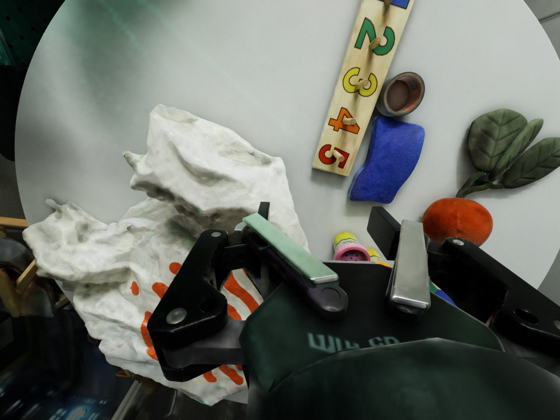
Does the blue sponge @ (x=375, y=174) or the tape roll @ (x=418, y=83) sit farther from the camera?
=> blue sponge
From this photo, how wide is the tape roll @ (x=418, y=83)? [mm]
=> 48
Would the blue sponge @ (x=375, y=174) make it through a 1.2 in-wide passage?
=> nope
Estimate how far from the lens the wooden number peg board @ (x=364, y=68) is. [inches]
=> 10.0
